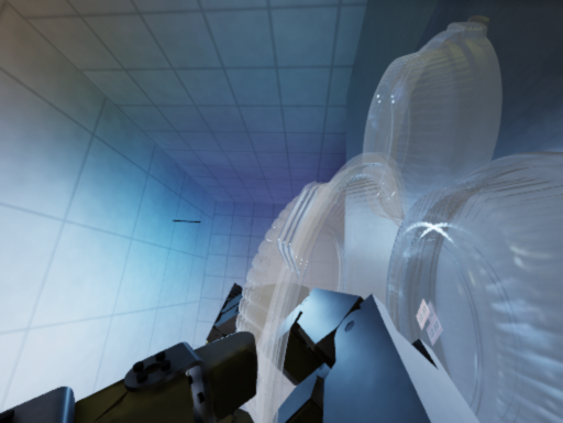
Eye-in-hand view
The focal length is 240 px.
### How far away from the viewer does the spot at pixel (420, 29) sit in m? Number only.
0.378

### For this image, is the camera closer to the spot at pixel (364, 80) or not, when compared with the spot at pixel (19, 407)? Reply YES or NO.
NO

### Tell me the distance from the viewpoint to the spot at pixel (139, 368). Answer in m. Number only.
0.097

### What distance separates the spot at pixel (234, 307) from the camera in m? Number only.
0.370

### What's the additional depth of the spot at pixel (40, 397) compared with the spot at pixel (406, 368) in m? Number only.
0.041

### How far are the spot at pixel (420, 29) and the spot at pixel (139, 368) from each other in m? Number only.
0.521

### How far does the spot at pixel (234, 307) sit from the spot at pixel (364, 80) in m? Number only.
0.773

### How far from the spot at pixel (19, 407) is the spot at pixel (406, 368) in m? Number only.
0.122

